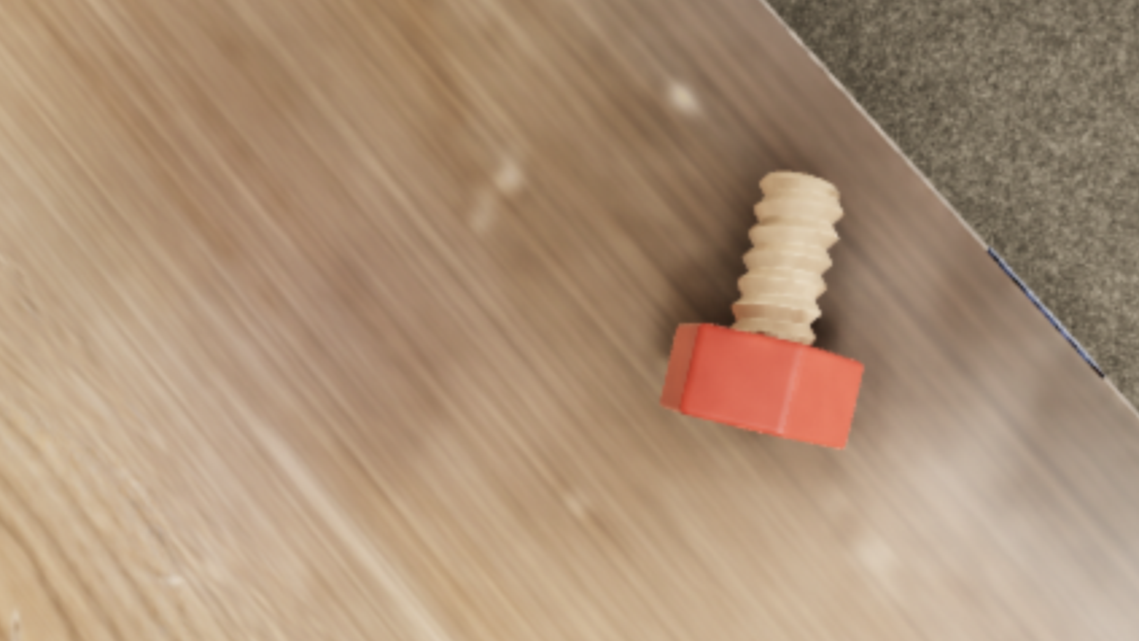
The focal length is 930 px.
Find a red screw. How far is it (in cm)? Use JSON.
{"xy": [768, 351], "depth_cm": 11.8}
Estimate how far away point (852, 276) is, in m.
0.137
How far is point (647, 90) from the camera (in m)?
0.141
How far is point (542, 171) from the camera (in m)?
0.149
